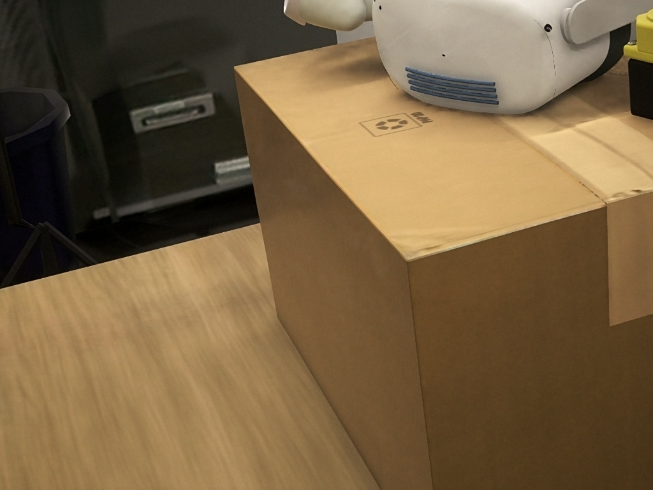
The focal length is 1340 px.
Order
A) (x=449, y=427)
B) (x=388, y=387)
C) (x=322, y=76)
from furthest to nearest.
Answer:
(x=322, y=76)
(x=388, y=387)
(x=449, y=427)

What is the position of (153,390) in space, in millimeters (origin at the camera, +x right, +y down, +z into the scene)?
(-158, 132, 1221)

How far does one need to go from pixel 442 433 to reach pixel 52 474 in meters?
0.406

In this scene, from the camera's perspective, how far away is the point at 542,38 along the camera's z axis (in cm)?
95.7

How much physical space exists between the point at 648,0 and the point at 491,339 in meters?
0.338

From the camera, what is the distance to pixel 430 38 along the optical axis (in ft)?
3.313

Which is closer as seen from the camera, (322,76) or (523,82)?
(523,82)

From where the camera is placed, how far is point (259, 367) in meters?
1.232

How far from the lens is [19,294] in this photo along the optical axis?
144.8cm

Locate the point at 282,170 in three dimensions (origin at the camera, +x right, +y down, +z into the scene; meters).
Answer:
(-0.037, -0.061, 1.106)

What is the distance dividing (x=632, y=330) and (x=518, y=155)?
0.145 meters

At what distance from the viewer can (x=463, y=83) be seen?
1008 millimetres

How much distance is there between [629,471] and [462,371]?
0.529 ft

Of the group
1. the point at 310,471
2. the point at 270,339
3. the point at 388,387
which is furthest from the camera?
the point at 270,339

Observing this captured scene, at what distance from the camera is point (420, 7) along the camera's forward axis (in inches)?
39.65

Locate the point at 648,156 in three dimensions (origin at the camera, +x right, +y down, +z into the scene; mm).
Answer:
(212, -58, 884)

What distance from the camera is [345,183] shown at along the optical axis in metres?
0.923

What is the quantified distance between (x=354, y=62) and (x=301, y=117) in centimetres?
13.4

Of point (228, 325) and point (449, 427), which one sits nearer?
point (449, 427)

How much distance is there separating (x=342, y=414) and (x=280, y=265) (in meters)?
0.179

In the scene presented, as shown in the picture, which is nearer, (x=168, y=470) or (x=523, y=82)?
(x=523, y=82)

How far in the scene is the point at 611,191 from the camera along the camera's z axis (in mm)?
841

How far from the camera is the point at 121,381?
1.244 metres
